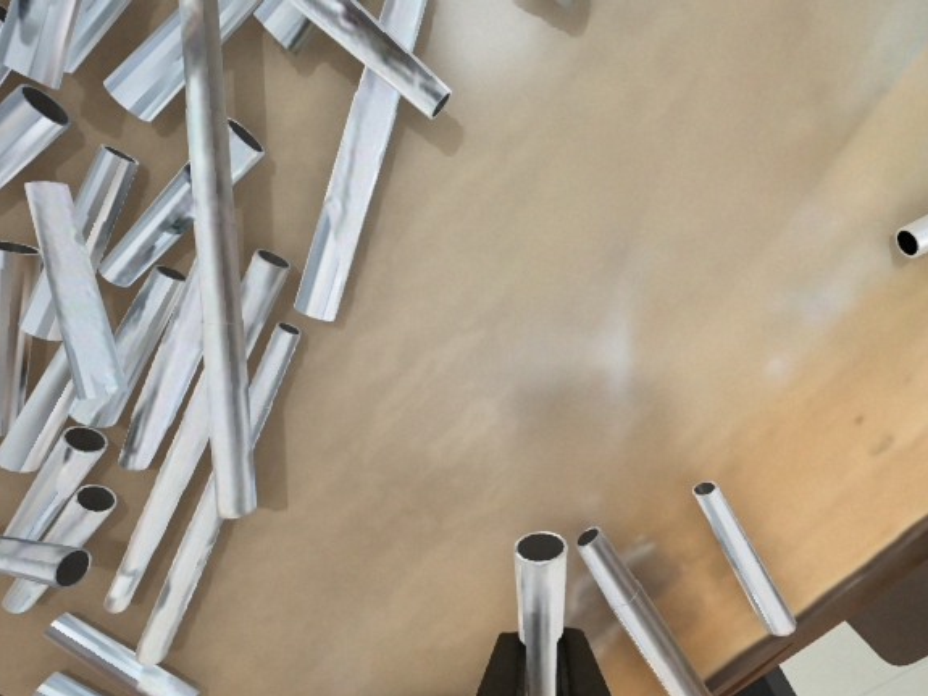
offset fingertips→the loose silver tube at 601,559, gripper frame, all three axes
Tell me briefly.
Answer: Estimate: 0.014 meters right, 0.001 meters up and 0.022 meters forward.
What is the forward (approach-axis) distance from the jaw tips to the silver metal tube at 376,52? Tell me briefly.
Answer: The silver metal tube at 376,52 is 0.033 meters ahead.
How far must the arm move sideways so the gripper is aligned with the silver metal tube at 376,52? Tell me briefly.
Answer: Roughly 0.028 meters left for the silver metal tube at 376,52.
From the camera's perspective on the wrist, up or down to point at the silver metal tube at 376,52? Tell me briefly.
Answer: It has to go up to point at the silver metal tube at 376,52.
